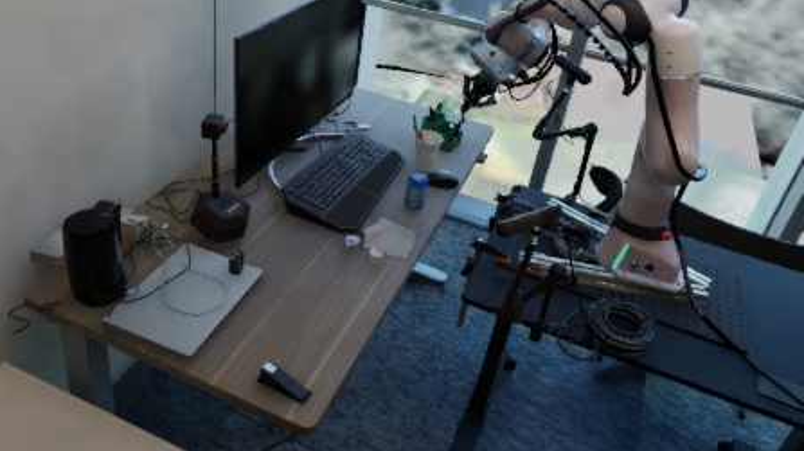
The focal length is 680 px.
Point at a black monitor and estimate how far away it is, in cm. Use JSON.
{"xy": [306, 38], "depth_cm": 191.6}
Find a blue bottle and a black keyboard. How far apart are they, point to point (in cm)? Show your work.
Blue bottle: at (416, 182), depth ≈ 192.0 cm
Black keyboard: at (340, 178), depth ≈ 199.4 cm
Offset in the image plane ≈ 21.3 cm
Depth offset = 199.4 - 192.0 = 7.4 cm
Distance = √(offset in the image plane² + depth offset²) = √(21.3² + 7.4²) = 22.5 cm
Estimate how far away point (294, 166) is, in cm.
211.4
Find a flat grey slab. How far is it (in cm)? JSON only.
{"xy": [139, 315], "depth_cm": 149.3}
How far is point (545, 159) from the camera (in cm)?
296.1
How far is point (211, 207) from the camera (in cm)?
171.4
